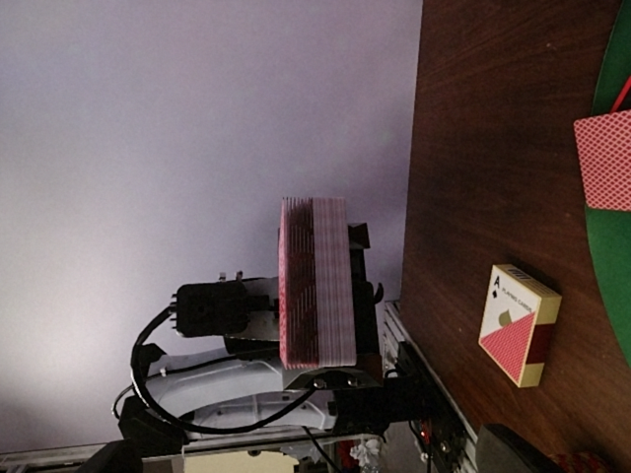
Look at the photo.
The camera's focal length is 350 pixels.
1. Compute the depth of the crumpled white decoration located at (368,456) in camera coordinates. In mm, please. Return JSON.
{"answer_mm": 781}
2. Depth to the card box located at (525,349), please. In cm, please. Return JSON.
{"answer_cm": 30.6}
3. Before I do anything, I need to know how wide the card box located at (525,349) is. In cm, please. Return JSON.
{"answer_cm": 6.8}
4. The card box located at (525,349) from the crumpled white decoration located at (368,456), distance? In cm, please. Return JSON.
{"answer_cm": 61.7}
